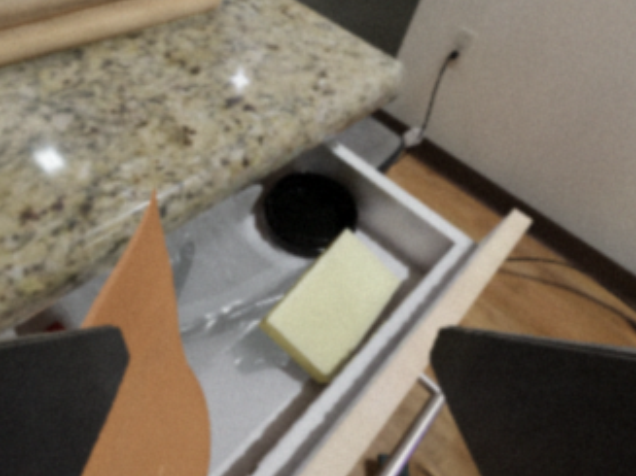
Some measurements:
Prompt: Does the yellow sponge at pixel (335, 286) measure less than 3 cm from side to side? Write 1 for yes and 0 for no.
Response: 0

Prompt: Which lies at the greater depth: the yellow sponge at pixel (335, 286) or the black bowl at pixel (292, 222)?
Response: black bowl

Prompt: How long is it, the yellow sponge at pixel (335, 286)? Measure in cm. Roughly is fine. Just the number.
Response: 11

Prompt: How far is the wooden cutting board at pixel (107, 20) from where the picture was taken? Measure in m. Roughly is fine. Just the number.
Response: 0.28

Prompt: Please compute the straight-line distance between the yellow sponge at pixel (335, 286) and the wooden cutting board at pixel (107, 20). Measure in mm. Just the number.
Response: 270

